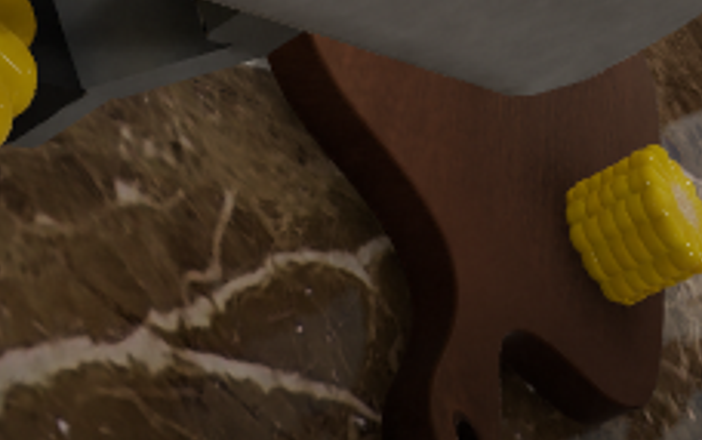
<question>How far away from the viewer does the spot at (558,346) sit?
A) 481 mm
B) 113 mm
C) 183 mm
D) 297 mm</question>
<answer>A</answer>
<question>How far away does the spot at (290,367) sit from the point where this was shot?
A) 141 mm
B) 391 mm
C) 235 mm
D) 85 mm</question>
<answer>B</answer>
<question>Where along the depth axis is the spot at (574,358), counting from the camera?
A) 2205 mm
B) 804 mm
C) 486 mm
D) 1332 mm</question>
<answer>C</answer>
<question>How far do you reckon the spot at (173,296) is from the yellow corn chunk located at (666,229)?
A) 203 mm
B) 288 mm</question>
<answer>A</answer>
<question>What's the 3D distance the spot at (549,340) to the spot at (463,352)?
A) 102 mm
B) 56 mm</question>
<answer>B</answer>
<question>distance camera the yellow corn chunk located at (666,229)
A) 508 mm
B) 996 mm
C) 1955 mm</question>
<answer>A</answer>
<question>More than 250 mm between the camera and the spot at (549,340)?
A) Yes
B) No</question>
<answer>A</answer>
